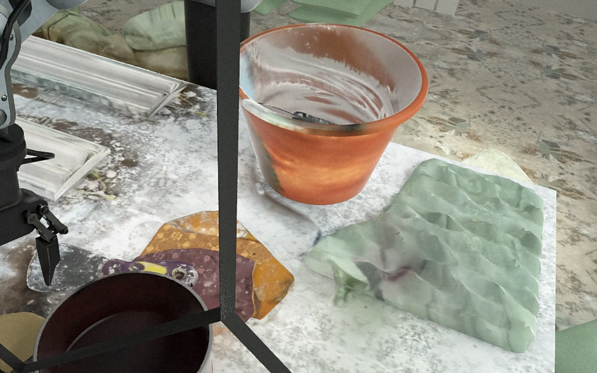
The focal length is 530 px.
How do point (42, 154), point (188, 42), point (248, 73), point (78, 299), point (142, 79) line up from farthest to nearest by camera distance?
point (188, 42), point (142, 79), point (248, 73), point (78, 299), point (42, 154)

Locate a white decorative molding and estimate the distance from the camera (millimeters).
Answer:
[115,86], 949 millimeters

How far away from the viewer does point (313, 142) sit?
677 mm

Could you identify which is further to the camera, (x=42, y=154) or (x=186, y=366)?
(x=186, y=366)

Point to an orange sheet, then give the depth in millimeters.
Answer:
[274, 284], 692 millimeters

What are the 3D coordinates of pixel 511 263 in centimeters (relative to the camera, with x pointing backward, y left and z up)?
(-73.2, -29.4, -10.6)

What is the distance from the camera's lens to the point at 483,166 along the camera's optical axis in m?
1.633

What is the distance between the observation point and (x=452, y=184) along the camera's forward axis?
848 millimetres

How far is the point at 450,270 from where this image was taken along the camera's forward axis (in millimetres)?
702

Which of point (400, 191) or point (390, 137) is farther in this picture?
point (400, 191)

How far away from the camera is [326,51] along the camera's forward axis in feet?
2.849

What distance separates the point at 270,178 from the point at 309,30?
249mm

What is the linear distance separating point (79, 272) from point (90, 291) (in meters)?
0.091

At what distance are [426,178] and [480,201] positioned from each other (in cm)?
9.1

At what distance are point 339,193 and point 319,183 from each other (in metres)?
0.043

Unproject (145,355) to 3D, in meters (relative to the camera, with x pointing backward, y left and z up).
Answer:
(-0.602, 0.173, -0.192)

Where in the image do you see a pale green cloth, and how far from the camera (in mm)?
(466,278), 704 mm

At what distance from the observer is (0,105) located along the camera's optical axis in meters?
0.403

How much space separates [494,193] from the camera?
84.7 centimetres

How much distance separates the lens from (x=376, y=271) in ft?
2.285
